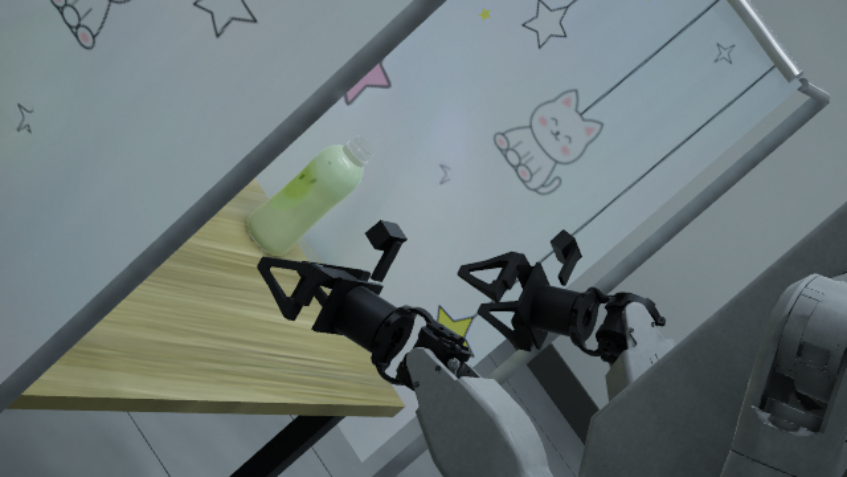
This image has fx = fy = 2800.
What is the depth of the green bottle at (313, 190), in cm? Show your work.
Physical size ≈ 20.3 cm
Endpoints: (257, 243), (367, 141)
Size in the image = √((367 - 257)² + (243 - 141)²) = 150 px
Distance = focal length · physical size / size in the image = 2800 · 20.3 / 150 = 378.9 cm
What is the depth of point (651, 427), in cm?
307.1
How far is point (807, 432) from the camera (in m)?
2.802
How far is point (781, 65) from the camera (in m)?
3.603
